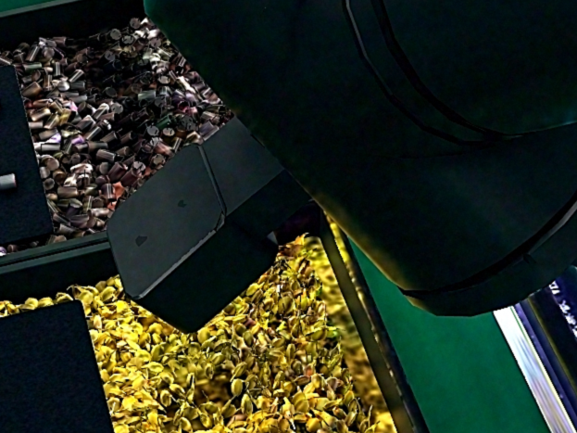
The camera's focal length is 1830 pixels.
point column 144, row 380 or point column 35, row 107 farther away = point column 35, row 107
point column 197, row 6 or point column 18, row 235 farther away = point column 18, row 235
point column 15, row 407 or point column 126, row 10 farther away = point column 126, row 10
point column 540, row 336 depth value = 29.2 inches
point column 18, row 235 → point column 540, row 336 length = 8.9 inches
